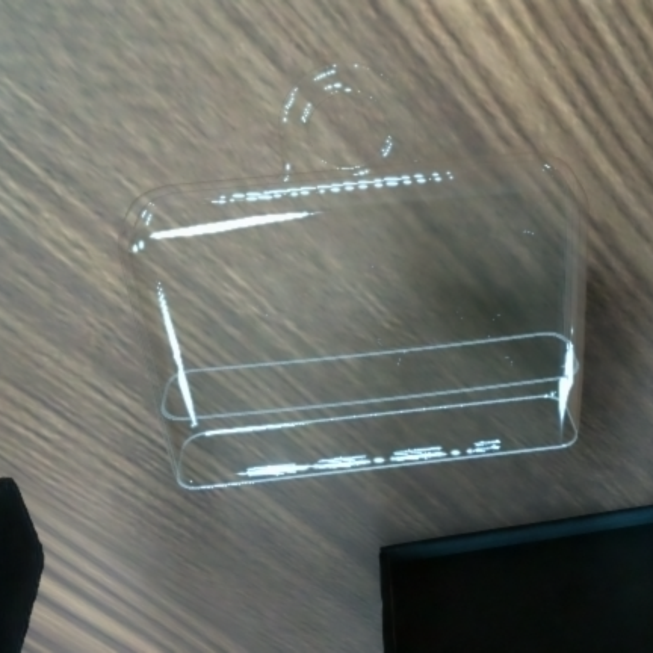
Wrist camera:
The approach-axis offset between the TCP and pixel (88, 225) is 6 centimetres.
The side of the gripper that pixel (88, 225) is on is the left.
